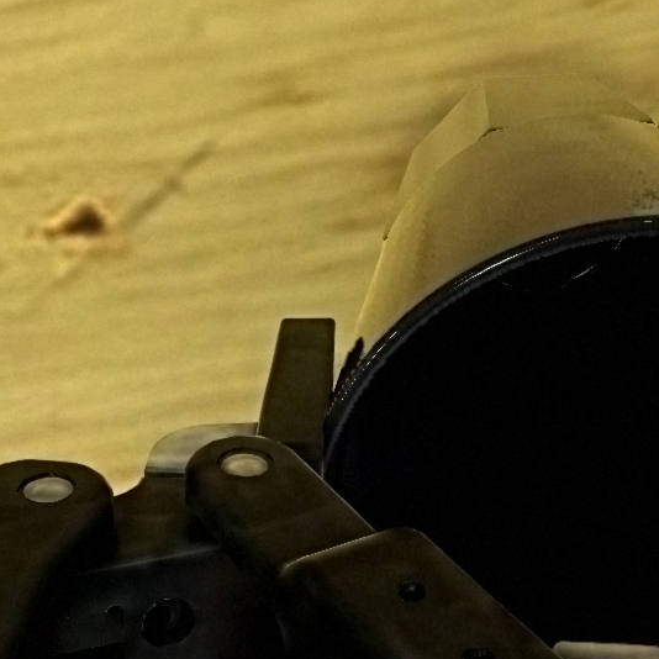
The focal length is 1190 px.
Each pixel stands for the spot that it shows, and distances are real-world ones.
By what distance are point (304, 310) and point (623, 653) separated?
7.58 inches

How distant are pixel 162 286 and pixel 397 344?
167mm

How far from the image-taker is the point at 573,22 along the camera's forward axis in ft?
0.845

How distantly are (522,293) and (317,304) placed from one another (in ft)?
0.174

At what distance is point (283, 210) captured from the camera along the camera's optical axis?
277mm

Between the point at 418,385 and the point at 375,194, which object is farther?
the point at 375,194

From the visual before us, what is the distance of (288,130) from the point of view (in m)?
0.270

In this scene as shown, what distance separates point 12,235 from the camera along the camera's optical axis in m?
0.283

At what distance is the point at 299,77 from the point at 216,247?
0.148ft

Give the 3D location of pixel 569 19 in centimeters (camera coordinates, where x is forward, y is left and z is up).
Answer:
(25.7, -5.2, 6.8)

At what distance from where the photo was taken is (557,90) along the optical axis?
218 mm

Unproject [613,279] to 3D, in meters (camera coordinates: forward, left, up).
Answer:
(0.248, -0.059, 0.010)

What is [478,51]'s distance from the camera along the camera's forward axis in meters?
0.261

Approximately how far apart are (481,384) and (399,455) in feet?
0.147

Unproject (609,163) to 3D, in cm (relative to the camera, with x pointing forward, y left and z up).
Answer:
(14.5, -3.4, 2.0)

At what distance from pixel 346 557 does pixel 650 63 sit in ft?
0.631

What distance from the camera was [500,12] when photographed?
0.257m

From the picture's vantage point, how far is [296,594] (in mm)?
99

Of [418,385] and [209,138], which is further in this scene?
[209,138]

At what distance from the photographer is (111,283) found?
286mm
